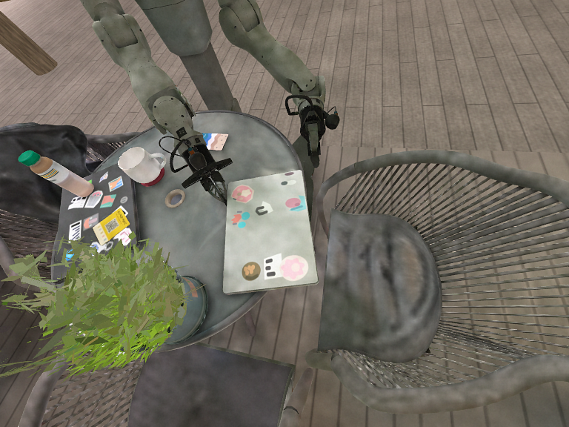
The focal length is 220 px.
Prompt: how far is the white mug at pixel (x=129, y=161) from the chair at pixel (x=207, y=390) in real life
Use cm. A rough figure will do.
Response: 77 centimetres

Prompt: How far from the camera would you say the chair at pixel (x=207, y=390) is? Use cm. A rough figure will do.
Response: 69 centimetres

Prompt: Is the spot at (x=371, y=411) nearer the camera than the potted green plant at pixel (x=169, y=309) is? Answer yes or no.
Response: No

Prompt: The silver laptop at pixel (x=265, y=230) from the spot at (x=549, y=194), distance? Use cm. A rough figure will do.
Response: 63 centimetres

